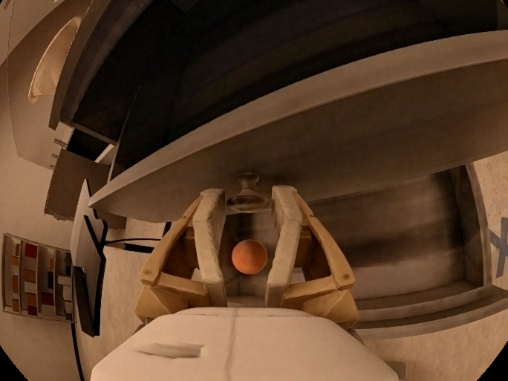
How far should the jaws open to grab the orange at (243, 252)?
Answer:
75 mm
I want to know how far the orange at (243, 252) is from the camera.
Answer:
410 mm
